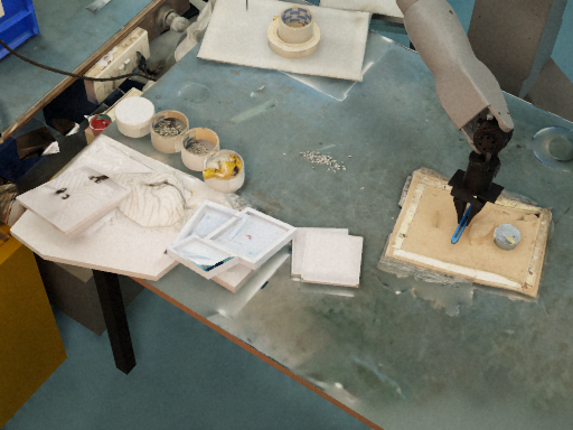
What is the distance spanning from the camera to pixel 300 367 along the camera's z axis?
71.50 inches

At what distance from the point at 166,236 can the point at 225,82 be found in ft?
1.593

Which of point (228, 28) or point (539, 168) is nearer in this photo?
point (539, 168)

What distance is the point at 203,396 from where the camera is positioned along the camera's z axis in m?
2.626

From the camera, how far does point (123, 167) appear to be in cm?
208.6

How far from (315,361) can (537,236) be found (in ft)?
1.821

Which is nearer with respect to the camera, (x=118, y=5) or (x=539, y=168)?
(x=539, y=168)

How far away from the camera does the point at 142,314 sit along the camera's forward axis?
278.3cm

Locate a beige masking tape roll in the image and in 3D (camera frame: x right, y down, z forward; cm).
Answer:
(288, 48), at (0.4, -40.2, 228.8)

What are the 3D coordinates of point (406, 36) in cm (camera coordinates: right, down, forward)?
(45.1, -66.8, 353.8)

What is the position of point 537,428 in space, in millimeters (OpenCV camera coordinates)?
(466, 395, 1753)

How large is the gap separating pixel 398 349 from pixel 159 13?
1.191 m

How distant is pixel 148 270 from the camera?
1.921 meters

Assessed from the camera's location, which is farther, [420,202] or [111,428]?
[111,428]

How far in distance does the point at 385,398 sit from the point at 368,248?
0.346 meters

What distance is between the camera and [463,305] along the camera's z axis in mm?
1911

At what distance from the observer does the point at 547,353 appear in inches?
72.80

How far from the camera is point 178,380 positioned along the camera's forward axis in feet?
8.713
